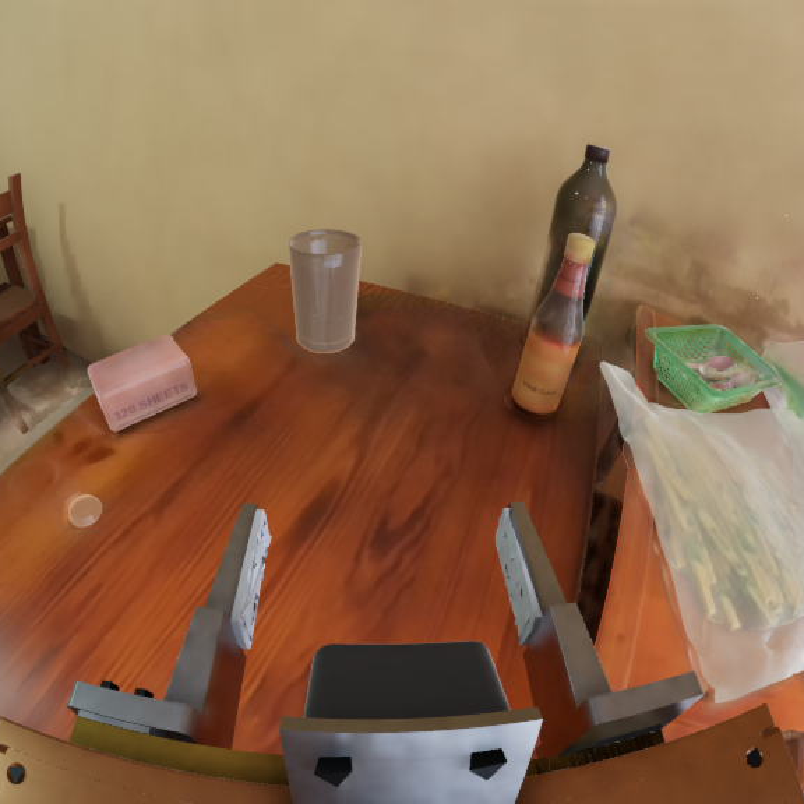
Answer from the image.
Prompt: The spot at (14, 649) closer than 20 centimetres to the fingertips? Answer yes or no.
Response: No.

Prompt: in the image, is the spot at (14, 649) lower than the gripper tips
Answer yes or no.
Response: Yes.

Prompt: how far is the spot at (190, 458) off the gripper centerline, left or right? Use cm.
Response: 21.5 centimetres left.

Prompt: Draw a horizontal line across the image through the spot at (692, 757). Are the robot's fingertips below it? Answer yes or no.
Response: No.

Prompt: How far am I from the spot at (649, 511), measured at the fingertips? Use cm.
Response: Around 34.9 centimetres.

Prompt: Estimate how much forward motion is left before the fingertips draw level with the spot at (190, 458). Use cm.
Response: Around 31.2 centimetres.

